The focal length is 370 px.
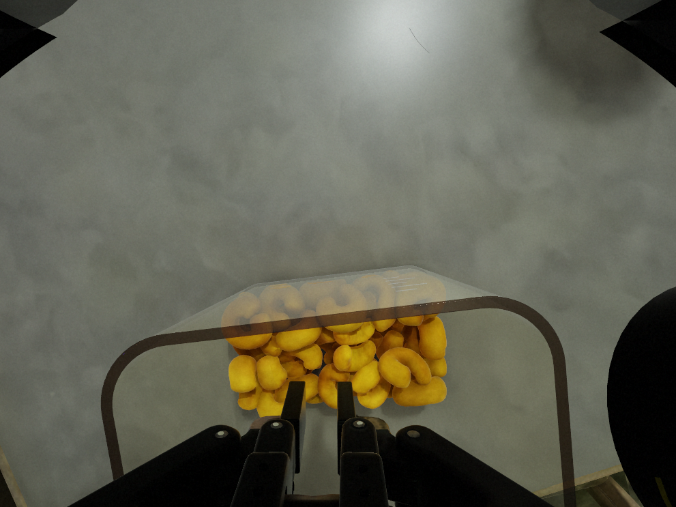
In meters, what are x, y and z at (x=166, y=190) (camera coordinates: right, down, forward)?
(-0.125, -0.046, 0.271)

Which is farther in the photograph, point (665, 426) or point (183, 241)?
point (183, 241)

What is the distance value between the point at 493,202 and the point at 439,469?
206mm

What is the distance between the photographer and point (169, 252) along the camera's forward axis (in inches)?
10.82

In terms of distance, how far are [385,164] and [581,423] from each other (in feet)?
0.804

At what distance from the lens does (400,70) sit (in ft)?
0.867

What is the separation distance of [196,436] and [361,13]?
27.5 cm

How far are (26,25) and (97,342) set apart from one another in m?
0.327

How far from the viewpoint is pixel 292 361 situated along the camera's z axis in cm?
25.7

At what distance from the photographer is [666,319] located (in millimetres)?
21

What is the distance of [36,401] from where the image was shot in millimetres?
284

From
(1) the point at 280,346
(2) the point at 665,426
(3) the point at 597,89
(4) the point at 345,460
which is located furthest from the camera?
(3) the point at 597,89

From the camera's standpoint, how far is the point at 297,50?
0.264 metres

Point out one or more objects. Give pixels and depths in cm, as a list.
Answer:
- puff (357, 357): 24.4 cm

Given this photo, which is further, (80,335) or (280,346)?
(80,335)

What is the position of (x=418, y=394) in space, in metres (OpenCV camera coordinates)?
(0.051, 0.089, 0.233)

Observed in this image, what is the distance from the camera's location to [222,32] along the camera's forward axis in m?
0.263

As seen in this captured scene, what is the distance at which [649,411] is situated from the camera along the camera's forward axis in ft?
0.064
